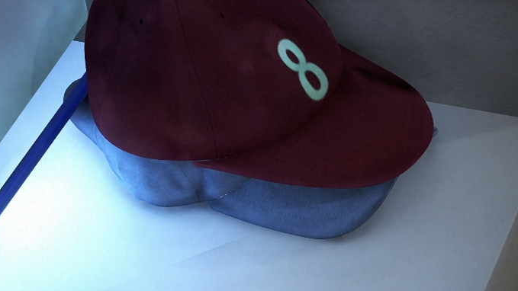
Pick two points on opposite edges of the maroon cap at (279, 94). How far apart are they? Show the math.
Physical size ≈ 25.4 cm
Edge pixels: (88, 94), (421, 94)
Apparent size = 421 - 88 = 333 px
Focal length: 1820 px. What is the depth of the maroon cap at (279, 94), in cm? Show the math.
Distance = focal length * physical size / apparent size = 1820 * 25.4 / 333 = 138.8 cm
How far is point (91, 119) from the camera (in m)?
1.438
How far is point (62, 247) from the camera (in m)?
1.391
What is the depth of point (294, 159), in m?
1.336
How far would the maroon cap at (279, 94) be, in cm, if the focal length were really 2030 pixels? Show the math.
Distance = focal length * physical size / apparent size = 2030 * 25.4 / 333 = 154.8 cm
